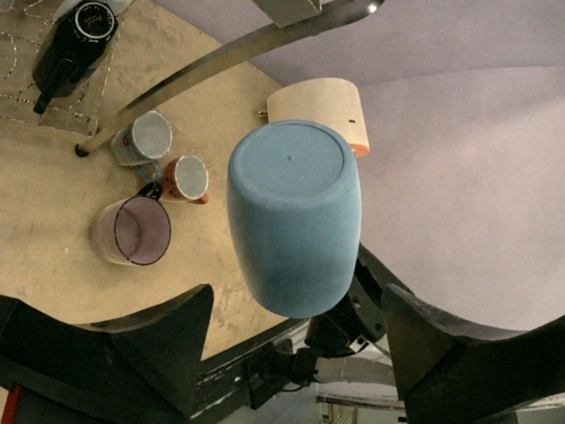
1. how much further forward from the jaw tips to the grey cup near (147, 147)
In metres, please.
0.287 m
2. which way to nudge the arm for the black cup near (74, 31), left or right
left
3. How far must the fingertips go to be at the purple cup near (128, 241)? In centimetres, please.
36.3 cm
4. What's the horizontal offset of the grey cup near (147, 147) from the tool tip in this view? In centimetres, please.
left by 24.1 cm
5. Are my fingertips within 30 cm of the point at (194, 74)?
yes
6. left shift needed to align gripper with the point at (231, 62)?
yes
